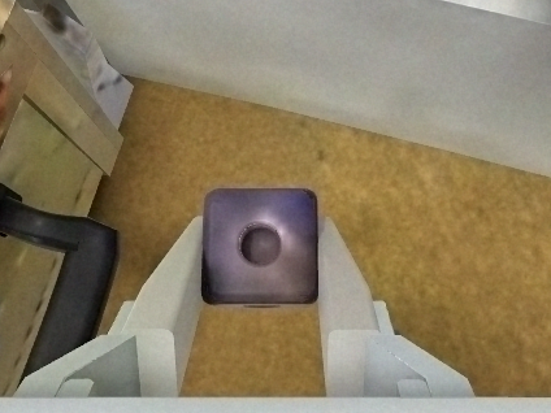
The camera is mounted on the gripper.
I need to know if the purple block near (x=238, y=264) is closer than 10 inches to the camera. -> yes
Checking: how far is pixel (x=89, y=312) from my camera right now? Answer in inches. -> 13.9 inches
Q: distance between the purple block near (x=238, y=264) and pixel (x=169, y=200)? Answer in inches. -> 14.1 inches
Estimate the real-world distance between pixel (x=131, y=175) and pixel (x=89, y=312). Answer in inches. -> 7.8 inches
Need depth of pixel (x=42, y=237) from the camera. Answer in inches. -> 14.0 inches
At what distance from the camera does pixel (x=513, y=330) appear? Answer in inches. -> 19.3 inches
